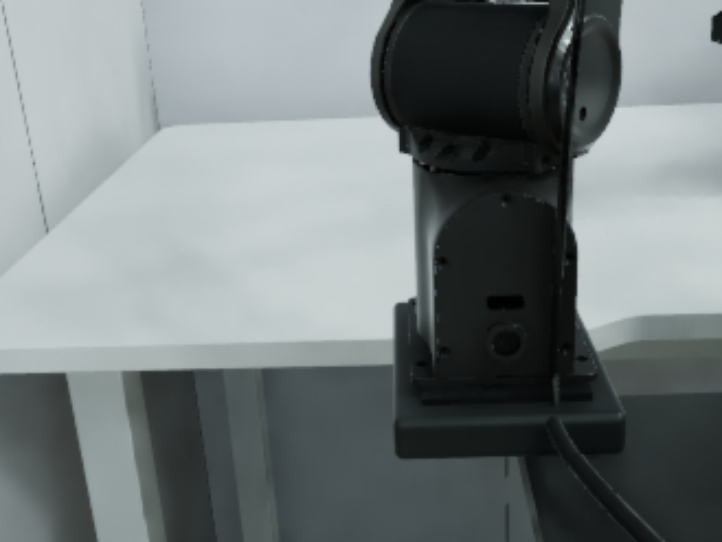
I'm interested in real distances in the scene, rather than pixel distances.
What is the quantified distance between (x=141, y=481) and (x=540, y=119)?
1.535 ft

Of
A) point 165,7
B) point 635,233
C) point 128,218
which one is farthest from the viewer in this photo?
point 165,7

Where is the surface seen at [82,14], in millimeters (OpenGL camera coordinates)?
(-262, 241, -919)

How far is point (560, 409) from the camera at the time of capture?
40.1 centimetres

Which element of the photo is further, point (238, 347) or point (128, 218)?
point (128, 218)

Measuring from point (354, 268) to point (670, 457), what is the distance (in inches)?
12.88

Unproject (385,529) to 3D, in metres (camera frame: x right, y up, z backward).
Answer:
(0.034, -0.361, -1.358)

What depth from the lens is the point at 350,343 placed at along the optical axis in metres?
0.582

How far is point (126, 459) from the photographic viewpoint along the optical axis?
28.00 inches

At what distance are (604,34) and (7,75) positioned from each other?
1.708 ft

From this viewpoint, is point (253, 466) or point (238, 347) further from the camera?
point (253, 466)

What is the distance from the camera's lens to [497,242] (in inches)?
15.44

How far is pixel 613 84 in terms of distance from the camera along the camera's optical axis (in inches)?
16.07

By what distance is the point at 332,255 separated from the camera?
0.715 metres

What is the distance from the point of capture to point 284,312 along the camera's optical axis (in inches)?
24.57

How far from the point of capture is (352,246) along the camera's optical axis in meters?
0.730

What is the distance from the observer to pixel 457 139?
1.355ft

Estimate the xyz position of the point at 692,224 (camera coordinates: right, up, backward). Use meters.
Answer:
(0.250, 0.035, -0.732)

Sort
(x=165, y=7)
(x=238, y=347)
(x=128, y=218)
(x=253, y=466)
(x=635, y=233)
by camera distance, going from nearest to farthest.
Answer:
(x=238, y=347), (x=635, y=233), (x=128, y=218), (x=165, y=7), (x=253, y=466)

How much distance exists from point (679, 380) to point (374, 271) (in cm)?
70.3

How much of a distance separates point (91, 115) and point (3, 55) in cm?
18.7

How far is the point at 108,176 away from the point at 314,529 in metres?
0.628
